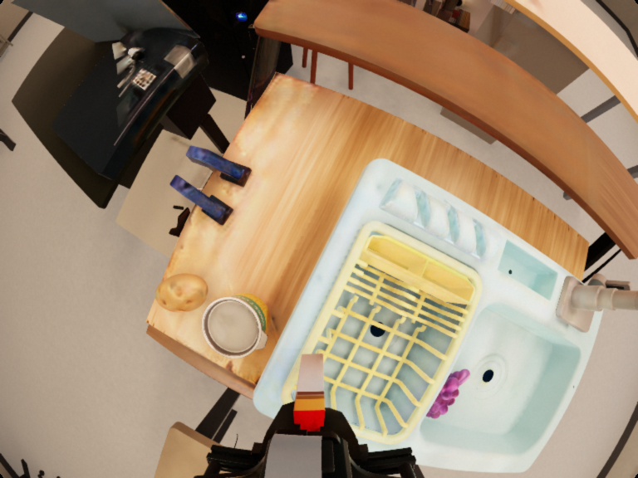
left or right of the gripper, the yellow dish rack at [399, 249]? It's right for the yellow dish rack at [399, 249].
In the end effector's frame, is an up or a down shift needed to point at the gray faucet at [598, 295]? Move up.
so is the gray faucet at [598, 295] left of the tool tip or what No.
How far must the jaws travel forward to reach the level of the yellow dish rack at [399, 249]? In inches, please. Still 3 inches.
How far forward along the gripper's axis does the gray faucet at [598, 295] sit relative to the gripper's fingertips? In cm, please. Around 3 centimetres forward.
